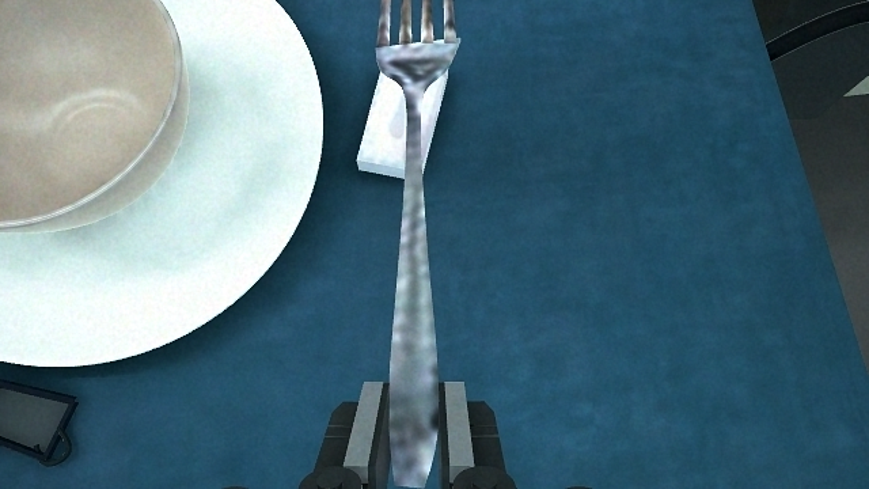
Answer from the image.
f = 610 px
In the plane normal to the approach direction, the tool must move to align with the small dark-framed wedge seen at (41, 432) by 0.16 m left and 0.06 m down.
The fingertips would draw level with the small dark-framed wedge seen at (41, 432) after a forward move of 0.08 m.
